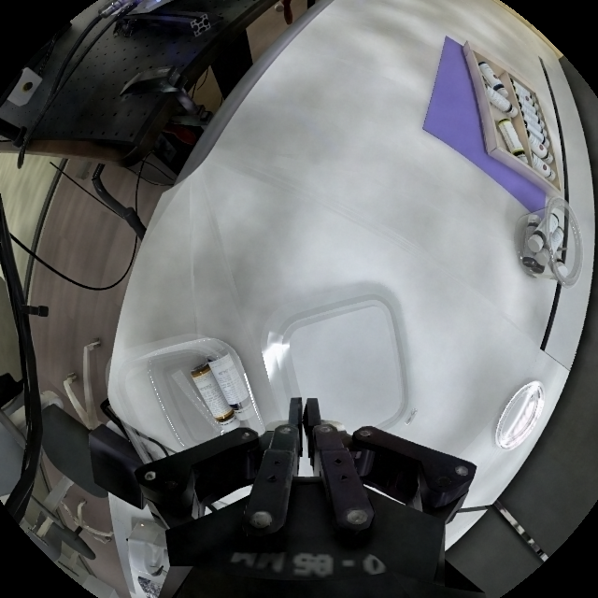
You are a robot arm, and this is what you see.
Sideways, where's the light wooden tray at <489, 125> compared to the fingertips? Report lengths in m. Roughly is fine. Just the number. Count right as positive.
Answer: 0.27
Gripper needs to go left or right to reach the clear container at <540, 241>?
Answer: right
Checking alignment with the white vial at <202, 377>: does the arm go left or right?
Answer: left
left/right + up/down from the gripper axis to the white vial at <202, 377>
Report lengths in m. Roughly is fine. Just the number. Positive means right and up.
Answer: -0.10, -0.01
